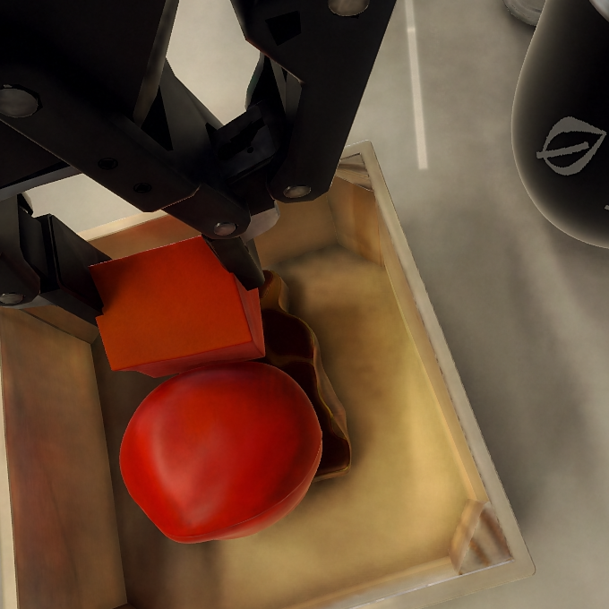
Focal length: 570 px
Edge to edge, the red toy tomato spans 57 mm.
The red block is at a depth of 158 mm.
